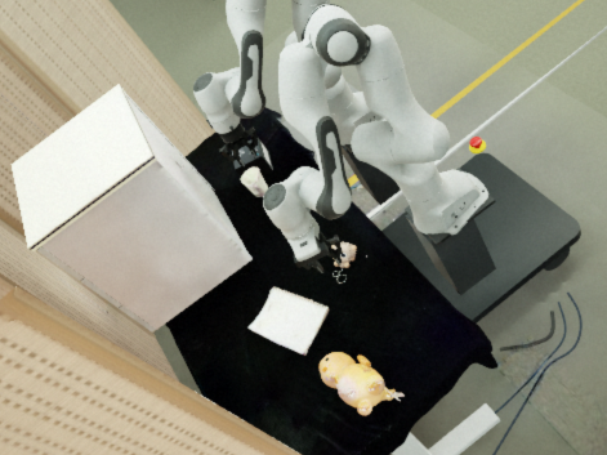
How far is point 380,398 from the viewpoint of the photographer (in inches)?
65.89

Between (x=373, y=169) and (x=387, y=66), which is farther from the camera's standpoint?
(x=373, y=169)

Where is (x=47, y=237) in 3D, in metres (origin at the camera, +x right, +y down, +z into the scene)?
(-0.654, 0.026, 1.736)

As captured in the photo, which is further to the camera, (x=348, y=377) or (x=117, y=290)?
(x=117, y=290)

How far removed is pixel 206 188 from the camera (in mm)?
2238

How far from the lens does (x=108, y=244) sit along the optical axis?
1.83 m

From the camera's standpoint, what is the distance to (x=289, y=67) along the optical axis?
152.9 centimetres

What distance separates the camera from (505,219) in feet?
8.20

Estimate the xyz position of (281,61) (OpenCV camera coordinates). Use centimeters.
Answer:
(-5.0, -37.8, 154.3)

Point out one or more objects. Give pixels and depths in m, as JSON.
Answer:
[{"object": "white notebook", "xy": [295, 313], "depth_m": 1.969}, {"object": "large white box", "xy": [184, 241], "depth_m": 1.942}, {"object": "yellow plush toy", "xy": [353, 384], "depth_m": 1.659}, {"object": "white cup", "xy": [253, 174], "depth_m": 2.312}]

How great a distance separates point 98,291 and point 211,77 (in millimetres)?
692

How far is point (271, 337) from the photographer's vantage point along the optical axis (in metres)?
1.96

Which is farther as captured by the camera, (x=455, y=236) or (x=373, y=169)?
(x=373, y=169)

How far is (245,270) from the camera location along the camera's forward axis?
7.008ft

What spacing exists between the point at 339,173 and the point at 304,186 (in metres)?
0.10

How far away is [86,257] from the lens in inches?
72.09

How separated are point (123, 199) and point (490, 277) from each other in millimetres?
1321

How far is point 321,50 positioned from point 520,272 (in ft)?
4.16
